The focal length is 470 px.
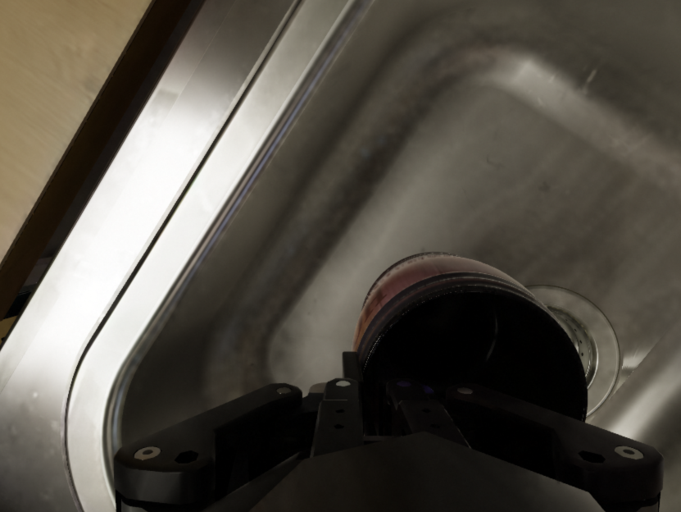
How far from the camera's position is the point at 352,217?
14.99 inches

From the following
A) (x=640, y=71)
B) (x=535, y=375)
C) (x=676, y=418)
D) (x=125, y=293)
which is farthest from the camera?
(x=676, y=418)

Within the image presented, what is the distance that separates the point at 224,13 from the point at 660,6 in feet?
0.74

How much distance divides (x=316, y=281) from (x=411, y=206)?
9.9 centimetres

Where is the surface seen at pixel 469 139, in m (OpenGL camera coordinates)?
(0.100, 0.090, -0.364)

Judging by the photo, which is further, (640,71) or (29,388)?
(640,71)

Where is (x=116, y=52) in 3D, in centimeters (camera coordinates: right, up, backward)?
(-11.4, 10.4, -23.7)

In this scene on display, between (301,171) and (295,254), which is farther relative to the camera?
(295,254)

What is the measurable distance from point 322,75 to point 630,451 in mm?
196

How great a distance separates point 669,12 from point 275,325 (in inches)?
13.03

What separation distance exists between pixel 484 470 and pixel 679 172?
0.37m

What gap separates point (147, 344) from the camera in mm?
259

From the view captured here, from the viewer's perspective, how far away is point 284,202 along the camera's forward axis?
324mm

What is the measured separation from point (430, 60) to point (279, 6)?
0.16 m

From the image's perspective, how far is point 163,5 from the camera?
9.47 inches

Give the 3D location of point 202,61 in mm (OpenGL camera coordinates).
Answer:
(-70, 99, -237)

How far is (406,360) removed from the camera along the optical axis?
281 mm

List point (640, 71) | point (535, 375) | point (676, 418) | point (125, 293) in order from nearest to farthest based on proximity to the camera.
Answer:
point (535, 375)
point (125, 293)
point (640, 71)
point (676, 418)

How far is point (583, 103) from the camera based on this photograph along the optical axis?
0.34m

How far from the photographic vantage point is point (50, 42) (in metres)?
0.24

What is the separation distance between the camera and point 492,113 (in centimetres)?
35.9

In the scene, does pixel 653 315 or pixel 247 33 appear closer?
pixel 247 33

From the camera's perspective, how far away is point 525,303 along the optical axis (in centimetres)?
17.2
